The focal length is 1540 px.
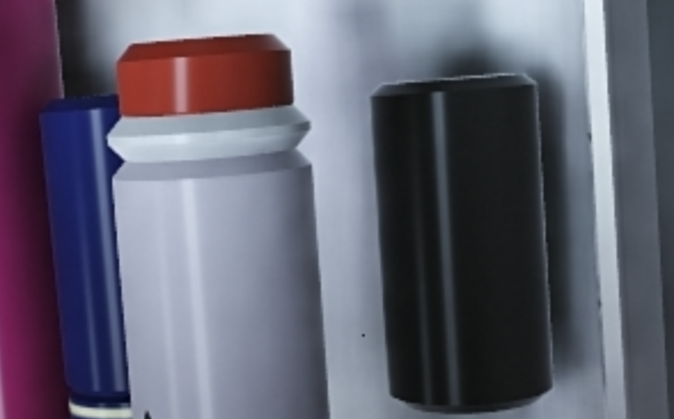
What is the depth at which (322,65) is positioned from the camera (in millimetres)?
159

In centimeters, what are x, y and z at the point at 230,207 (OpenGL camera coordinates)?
(-0.8, 0.0, -10.9)

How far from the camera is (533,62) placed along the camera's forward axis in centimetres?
15.1

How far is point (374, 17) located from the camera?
156mm

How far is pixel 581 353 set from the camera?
5.98 inches

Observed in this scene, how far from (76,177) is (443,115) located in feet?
0.126

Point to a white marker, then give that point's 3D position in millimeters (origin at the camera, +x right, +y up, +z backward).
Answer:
[196,294], at (-10, -6, -110)

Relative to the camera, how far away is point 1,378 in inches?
6.29

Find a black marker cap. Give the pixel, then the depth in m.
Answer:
[464, 152], 0.138 m

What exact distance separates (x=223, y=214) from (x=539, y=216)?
0.043 m

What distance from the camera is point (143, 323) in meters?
0.112

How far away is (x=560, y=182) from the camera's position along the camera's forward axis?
0.495 feet

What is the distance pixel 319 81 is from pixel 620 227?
0.046m

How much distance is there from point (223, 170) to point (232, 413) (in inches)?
0.69

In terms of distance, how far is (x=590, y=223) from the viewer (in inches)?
5.91

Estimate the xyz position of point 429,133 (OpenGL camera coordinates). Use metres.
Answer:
(0.008, 0.007, -0.139)
